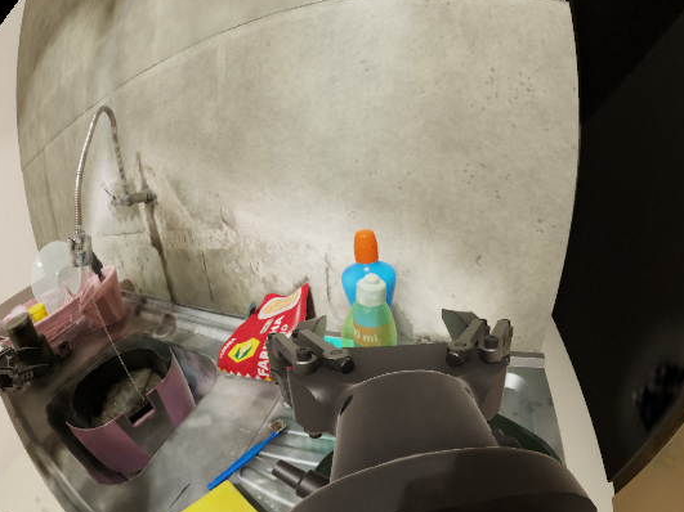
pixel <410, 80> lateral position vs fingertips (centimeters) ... 5.0 to the right
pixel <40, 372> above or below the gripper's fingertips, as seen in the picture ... below
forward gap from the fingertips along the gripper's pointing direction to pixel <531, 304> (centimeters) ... 20.9
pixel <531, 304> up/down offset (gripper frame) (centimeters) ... 5.3 down
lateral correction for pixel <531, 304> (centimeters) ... 26.1 to the right
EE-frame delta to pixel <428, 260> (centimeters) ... 8.5 to the right / 1.4 up / 24.1 forward
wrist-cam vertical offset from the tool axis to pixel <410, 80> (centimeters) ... 28.1 up
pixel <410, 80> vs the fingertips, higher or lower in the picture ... higher
